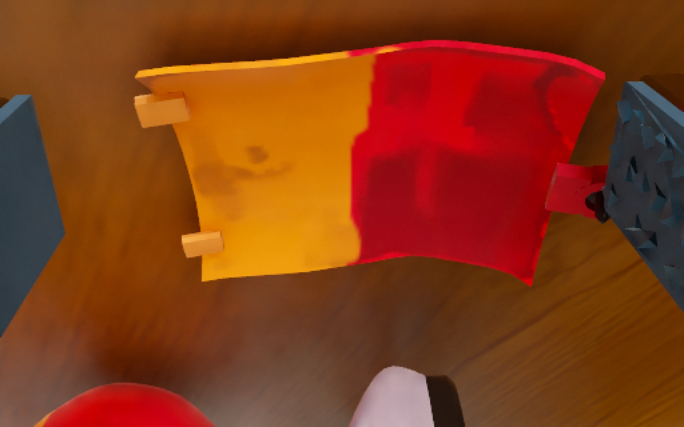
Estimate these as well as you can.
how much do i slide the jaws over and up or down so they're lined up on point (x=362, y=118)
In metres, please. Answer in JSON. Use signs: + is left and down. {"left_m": -0.005, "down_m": 0.000}
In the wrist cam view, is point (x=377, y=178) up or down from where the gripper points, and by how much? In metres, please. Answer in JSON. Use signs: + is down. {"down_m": 0.013}
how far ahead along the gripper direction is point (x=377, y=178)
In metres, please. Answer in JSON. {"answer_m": 0.020}
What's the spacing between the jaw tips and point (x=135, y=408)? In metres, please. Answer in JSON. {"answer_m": 0.088}
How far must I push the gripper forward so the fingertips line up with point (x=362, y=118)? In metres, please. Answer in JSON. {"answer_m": 0.014}
